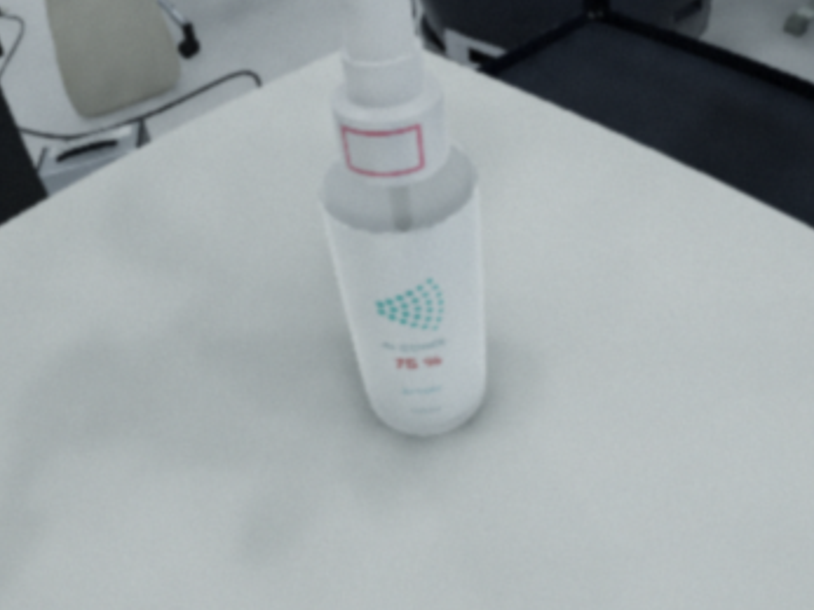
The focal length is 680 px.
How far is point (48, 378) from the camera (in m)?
0.228
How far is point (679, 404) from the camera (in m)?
0.212
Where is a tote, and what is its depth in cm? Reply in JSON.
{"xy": [109, 29], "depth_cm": 142.8}
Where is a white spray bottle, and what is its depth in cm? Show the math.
Location: (428, 357)
Edge pixels: (342, 296), (482, 279)
Apparent span = sqrt((482 - 342)**2 + (296 - 279)**2) = 141 px
True span ~ 3.7 cm
Depth = focal length * true span / apparent span = 680 * 3.7 / 141 = 17.8 cm
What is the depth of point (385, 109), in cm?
14.3
